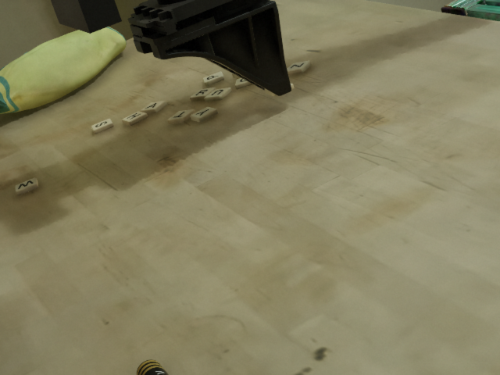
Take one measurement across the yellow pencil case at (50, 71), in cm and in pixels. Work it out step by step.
True size ≈ 6.3 cm
Endpoints: (36, 46), (64, 95)
Size in pixels = √((64 − 36)² + (95 − 46)²) = 56 px
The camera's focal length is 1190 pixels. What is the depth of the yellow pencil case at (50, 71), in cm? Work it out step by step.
Distance = focal length × true size / size in pixels = 1190 × 6.3 / 56 = 133.9 cm
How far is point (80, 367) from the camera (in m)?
0.67
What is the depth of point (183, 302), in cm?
69.8
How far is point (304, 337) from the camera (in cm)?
61.1
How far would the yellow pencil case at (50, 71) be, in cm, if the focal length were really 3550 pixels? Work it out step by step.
Distance = focal length × true size / size in pixels = 3550 × 6.3 / 56 = 399.4 cm
